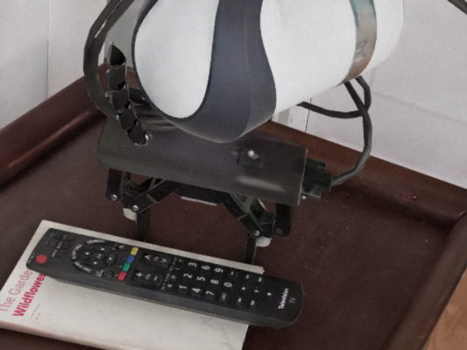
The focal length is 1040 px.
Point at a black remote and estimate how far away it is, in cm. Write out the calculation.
Position in the image: (261, 299)
Opposite edges: (32, 250), (302, 309)
Span in the image = sqrt((302 - 32)**2 + (309 - 250)**2) = 276 px
Actual span ~ 21.0 cm
Distance = focal length * actual span / span in the image = 1040 * 21.0 / 276 = 79.1 cm
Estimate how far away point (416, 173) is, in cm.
96.5
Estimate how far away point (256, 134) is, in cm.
71.1
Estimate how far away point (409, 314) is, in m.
0.806
